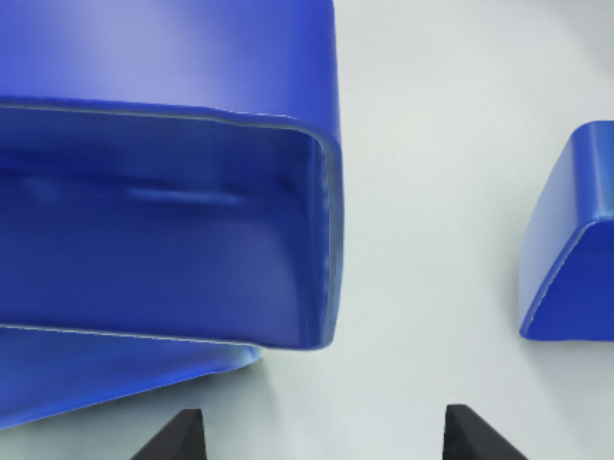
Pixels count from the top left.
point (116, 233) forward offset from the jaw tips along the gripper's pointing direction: 2.5 in.
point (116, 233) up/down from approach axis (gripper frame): Up by 0.1 in.
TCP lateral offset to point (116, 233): Left by 1.8 in.
